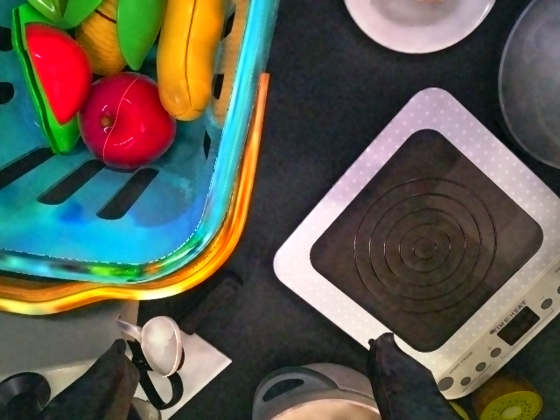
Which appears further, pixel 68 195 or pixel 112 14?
pixel 68 195

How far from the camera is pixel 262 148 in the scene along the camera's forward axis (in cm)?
30.4

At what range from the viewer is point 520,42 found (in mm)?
267

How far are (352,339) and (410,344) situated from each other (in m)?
0.050

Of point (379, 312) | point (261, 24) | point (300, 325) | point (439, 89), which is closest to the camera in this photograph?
point (261, 24)

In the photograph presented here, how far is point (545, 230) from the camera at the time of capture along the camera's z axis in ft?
0.940

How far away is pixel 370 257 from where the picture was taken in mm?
288

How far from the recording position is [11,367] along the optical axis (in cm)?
20.2

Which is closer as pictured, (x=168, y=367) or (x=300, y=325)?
(x=168, y=367)

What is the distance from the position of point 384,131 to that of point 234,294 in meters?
0.155

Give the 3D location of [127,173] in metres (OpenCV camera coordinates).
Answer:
(-0.093, -0.022, 0.277)

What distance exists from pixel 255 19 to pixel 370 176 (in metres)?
0.139

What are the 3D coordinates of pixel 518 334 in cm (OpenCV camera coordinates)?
(16.4, 8.6, 31.2)

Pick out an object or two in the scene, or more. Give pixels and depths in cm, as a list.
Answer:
- toy spoon (160, 342): 25.6 cm
- yellow banana (186, 64): 25.1 cm
- small red fruit (60, 55): 22.3 cm

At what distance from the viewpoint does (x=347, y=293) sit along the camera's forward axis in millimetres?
294

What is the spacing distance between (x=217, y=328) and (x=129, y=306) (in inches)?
2.77

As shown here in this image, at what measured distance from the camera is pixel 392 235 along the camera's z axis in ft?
0.936

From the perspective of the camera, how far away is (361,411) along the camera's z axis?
0.351 m
